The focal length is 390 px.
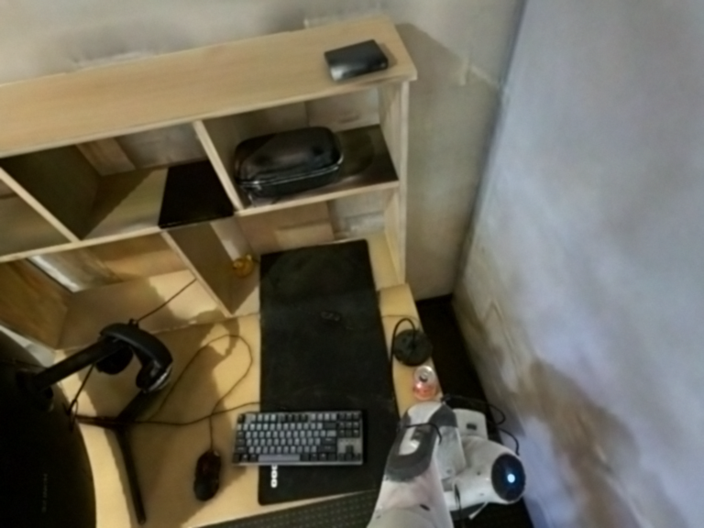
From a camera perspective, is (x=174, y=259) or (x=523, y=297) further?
(x=174, y=259)

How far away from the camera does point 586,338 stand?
92.7cm

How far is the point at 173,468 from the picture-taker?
3.524 ft

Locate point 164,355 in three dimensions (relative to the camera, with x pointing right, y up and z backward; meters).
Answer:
(-0.491, -0.239, -1.016)

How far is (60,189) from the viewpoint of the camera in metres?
0.887

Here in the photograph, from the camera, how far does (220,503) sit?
1016 millimetres

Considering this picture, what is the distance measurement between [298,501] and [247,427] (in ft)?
0.771

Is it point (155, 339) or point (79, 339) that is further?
point (79, 339)

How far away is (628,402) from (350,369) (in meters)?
0.690

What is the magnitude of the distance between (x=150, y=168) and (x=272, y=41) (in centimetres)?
49.1

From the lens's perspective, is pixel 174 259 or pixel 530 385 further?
pixel 174 259

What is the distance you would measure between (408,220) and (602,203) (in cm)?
77.7

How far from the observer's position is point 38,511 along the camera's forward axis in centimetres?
72.8

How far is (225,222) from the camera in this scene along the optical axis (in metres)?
1.342

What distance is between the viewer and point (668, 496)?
2.489 ft

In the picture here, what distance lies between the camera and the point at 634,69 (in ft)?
2.099

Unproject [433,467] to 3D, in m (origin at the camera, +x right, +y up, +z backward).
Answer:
(0.109, -0.274, -0.521)
